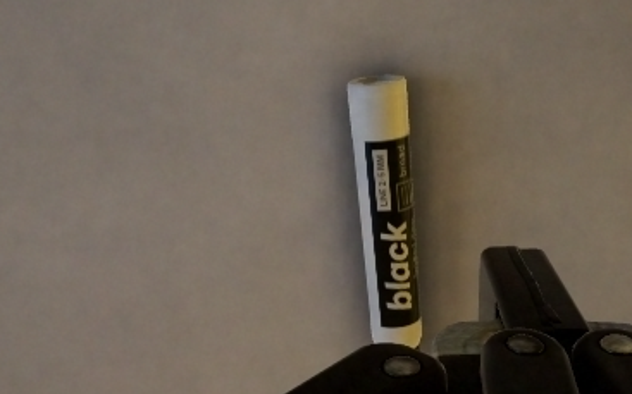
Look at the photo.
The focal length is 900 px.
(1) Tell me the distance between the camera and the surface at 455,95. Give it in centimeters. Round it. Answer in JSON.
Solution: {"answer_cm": 29}
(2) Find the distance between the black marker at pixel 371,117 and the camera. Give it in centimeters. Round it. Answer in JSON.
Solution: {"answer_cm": 28}
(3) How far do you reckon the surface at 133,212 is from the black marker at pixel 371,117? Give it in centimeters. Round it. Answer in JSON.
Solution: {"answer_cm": 9}
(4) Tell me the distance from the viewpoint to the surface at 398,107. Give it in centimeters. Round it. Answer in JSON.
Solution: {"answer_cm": 28}
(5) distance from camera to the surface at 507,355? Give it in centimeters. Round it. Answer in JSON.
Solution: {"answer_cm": 12}
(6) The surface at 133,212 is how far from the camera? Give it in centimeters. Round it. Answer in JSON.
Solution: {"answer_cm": 31}
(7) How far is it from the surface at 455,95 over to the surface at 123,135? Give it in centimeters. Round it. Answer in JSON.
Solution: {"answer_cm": 11}
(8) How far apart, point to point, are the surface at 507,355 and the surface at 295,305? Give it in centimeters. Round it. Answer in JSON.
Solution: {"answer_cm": 20}
